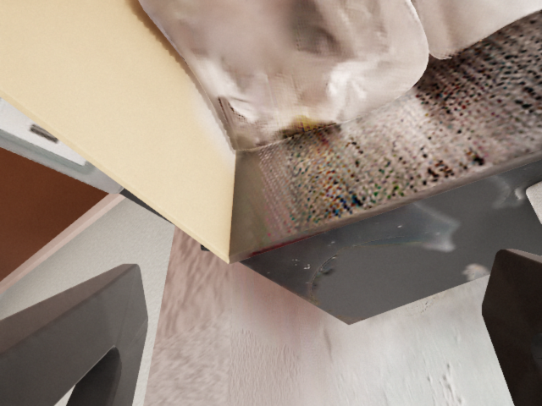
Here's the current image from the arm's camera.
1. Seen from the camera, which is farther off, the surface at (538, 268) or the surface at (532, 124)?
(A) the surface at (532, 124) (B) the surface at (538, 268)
(A) the surface at (532, 124)
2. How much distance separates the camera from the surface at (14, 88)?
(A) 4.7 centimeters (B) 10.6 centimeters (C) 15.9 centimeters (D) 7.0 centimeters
(B) 10.6 centimeters
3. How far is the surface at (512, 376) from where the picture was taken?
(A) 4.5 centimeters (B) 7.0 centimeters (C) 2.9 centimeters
(B) 7.0 centimeters
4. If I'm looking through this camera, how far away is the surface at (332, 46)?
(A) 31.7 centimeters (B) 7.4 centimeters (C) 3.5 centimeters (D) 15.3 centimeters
(D) 15.3 centimeters
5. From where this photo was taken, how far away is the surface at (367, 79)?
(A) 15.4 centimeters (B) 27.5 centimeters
(A) 15.4 centimeters
